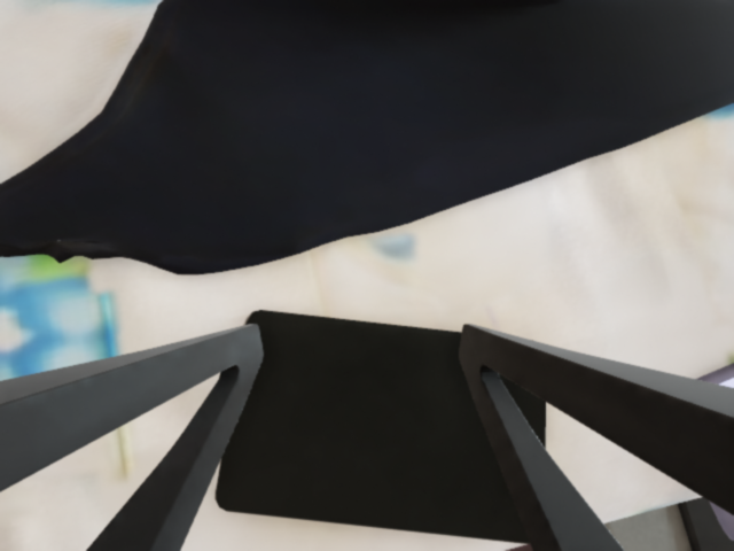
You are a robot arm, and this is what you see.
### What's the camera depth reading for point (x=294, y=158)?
0.111 m

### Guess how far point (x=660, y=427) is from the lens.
0.027 m

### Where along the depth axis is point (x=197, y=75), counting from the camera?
0.113 m

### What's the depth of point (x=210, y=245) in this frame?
0.106 m

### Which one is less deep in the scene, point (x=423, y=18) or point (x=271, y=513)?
point (x=271, y=513)

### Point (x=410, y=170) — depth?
0.112 m

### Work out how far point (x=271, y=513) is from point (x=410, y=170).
0.170 m

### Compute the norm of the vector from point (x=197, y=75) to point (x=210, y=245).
0.090 m

